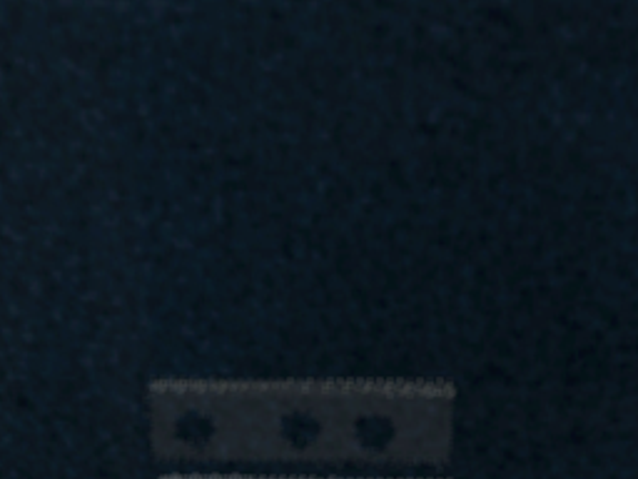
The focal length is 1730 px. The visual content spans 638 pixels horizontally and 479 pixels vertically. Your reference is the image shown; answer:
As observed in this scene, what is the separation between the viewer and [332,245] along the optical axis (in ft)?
0.285

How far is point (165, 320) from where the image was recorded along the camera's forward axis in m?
0.090

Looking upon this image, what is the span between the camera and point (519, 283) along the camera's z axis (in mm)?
87

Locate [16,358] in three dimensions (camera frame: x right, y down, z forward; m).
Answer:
(-0.016, 0.006, 0.093)

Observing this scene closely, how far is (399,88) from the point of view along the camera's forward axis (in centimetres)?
8.2

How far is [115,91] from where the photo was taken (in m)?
0.084

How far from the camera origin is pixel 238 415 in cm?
9.3

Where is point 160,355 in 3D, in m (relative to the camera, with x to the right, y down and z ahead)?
(-0.008, 0.006, 0.092)

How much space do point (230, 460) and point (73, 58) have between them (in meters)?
0.025

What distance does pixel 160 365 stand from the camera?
0.302 ft

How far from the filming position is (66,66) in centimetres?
8.3

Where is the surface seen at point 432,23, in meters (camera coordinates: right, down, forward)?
(0.005, -0.010, 0.080)

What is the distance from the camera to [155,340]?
0.091 m
